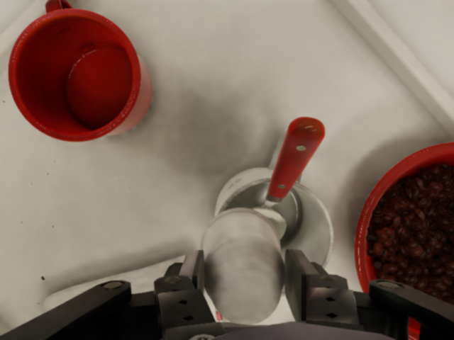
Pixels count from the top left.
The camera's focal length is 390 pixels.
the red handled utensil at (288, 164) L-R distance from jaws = Right by 27 mm.
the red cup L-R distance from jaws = Left by 150 mm.
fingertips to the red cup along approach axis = 179 mm.
